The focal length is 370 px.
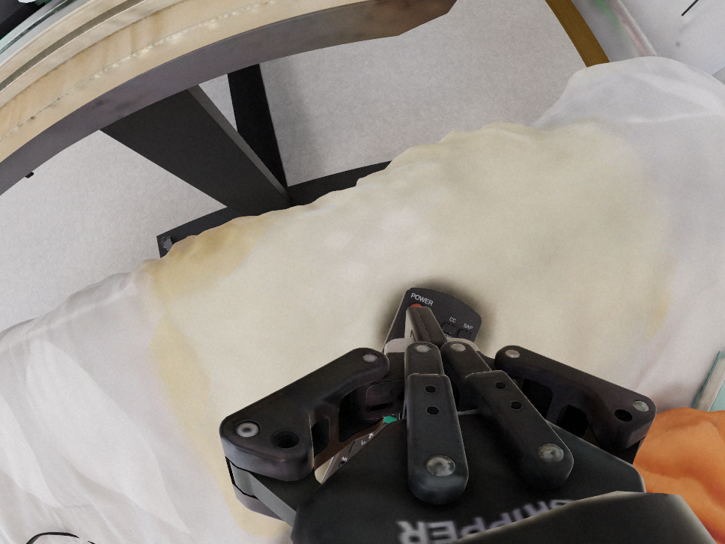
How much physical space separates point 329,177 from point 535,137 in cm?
62.5

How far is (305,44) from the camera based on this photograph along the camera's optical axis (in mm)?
256

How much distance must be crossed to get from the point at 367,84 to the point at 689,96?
0.82m

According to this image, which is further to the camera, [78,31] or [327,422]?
[78,31]

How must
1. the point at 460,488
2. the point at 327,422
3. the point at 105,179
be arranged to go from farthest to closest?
the point at 105,179 > the point at 327,422 > the point at 460,488

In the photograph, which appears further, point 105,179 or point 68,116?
point 105,179

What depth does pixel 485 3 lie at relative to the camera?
0.96 m

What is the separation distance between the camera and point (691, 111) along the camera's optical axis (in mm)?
231

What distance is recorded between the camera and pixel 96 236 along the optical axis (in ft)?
2.91

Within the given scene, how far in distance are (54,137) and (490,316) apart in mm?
379

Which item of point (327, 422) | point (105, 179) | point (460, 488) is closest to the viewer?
point (460, 488)

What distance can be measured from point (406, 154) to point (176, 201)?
823 millimetres

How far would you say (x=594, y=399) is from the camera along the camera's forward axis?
0.09 m

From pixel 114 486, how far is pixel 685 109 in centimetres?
59.8

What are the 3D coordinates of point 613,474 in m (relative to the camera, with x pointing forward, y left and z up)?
(0.064, -0.059, -0.047)

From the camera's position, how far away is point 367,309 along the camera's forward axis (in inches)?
8.14

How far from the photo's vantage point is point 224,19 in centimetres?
20.2

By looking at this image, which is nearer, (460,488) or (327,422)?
(460,488)

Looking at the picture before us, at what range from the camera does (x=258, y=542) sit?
0.641 ft

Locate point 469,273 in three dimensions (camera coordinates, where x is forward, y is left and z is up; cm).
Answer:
(21.2, -6.3, -0.1)

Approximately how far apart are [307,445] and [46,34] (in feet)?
1.03

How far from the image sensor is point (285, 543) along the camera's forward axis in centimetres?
20.6

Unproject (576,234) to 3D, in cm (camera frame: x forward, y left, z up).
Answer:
(20.6, -13.4, 2.4)
